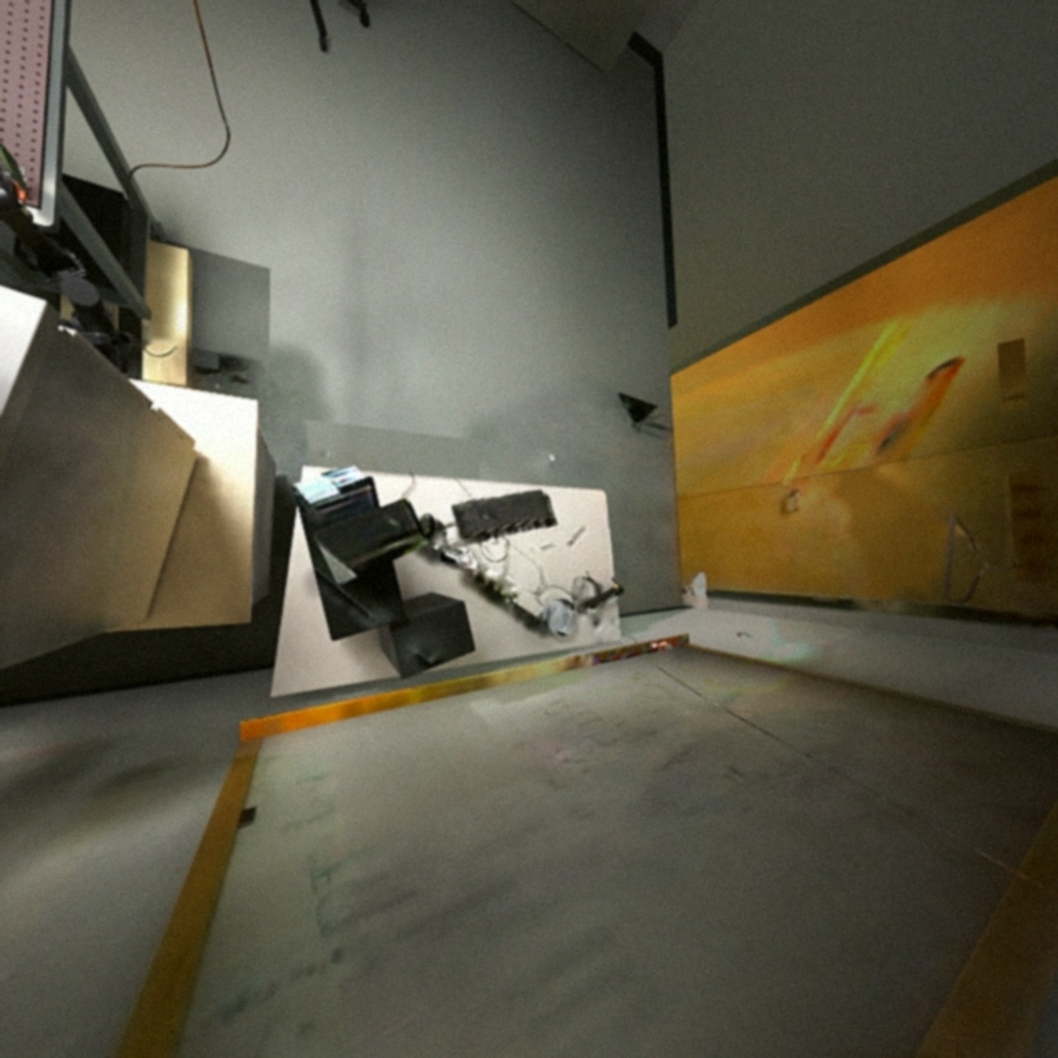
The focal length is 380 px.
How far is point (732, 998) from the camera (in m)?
0.410
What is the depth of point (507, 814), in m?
0.706
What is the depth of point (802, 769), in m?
0.820
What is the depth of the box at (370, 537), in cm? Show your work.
True size ≈ 12.7 cm
Endpoints: (360, 515), (382, 564)
Size in the image = √((382 - 360)² + (564 - 515)²) = 54 px
Depth = focal length × true size / size in the image = 380 × 12.7 / 54 = 89.4 cm
